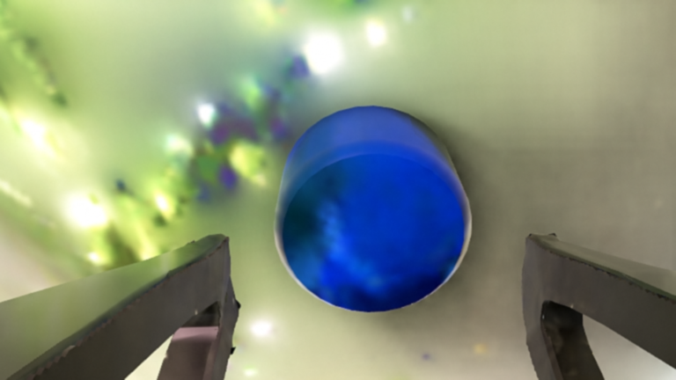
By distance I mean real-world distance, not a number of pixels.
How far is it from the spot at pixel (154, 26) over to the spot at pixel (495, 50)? Somewhere around 2.6 inches.
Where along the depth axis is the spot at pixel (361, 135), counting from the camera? 4.3 inches from the camera.
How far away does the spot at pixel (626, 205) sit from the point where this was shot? The depth is 5.3 inches.
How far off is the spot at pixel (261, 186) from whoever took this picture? About 5.2 inches from the camera.
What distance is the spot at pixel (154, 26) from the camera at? About 4.7 inches from the camera.
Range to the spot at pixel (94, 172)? Roughly 5.2 inches.
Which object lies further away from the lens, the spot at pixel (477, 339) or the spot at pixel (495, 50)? The spot at pixel (477, 339).
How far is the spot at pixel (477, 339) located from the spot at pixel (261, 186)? Approximately 2.5 inches.
